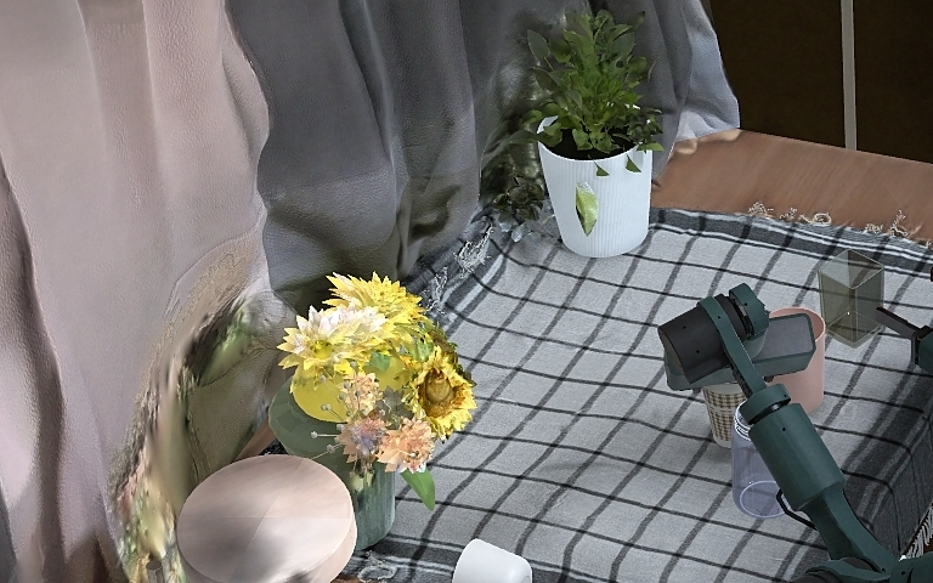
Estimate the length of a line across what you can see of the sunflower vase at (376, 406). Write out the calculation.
Actual span: about 24.2 cm
Edge pixels: (309, 308), (434, 490)
Span in pixels = sqrt((434 - 309)^2 + (490 - 308)^2) = 221 px
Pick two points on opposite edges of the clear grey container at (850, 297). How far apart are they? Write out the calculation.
Actual span: about 11.5 cm
Edge pixels: (850, 249), (850, 347)
Span in pixels = 347 - 249 = 98 px
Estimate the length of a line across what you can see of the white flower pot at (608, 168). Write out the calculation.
Actual span: about 31.0 cm
Edge pixels: (581, 16), (587, 256)
Span in pixels = sqrt((587 - 581)^2 + (256 - 16)^2) = 240 px
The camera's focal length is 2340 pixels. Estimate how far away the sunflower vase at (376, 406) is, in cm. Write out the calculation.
Depth = focal length * actual span / span in pixels = 2340 * 24.2 / 221 = 256.2 cm
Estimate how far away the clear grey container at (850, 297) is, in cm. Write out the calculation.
Depth = focal length * actual span / span in pixels = 2340 * 11.5 / 98 = 274.6 cm
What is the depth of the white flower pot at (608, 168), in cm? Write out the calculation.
Depth = focal length * actual span / span in pixels = 2340 * 31.0 / 240 = 302.2 cm
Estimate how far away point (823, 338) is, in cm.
260.9
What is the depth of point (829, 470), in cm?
222.9
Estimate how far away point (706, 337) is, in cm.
227.3
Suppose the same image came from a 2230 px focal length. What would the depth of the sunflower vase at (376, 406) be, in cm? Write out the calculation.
Depth = focal length * actual span / span in pixels = 2230 * 24.2 / 221 = 244.2 cm
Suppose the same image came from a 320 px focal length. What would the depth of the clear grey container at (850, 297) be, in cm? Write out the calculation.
Depth = focal length * actual span / span in pixels = 320 * 11.5 / 98 = 37.6 cm
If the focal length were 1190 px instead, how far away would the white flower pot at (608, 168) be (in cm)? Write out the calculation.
Depth = focal length * actual span / span in pixels = 1190 * 31.0 / 240 = 153.7 cm
